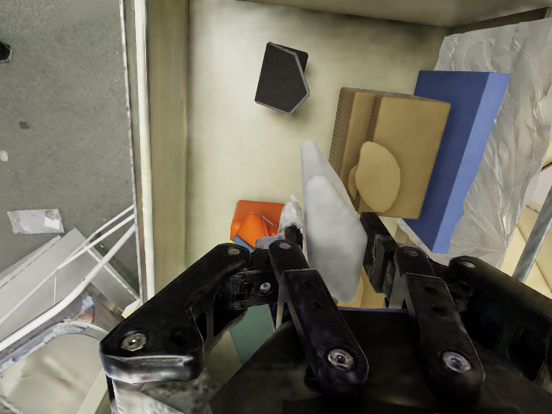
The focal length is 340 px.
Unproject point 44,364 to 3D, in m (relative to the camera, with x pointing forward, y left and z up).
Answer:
(0.973, 0.653, -0.446)

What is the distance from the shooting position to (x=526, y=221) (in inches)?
24.83

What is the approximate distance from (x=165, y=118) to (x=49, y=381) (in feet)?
3.272

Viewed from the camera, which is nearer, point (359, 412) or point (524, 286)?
point (359, 412)

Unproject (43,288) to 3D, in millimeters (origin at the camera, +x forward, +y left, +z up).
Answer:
(1348, 911, -320)

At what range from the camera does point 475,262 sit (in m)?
0.124

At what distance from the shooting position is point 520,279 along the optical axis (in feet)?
0.899

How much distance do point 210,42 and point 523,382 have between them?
1.429 feet

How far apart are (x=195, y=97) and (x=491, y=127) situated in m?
0.331

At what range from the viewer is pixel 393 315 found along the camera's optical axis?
100mm

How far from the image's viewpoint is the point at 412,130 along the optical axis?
0.348 meters

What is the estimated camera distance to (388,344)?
0.288 ft

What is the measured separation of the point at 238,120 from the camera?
45.2 cm

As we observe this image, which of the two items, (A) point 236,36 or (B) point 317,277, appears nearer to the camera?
(B) point 317,277

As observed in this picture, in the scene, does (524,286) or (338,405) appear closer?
(338,405)

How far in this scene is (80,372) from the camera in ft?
3.321

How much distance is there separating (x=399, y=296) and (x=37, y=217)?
1927 millimetres
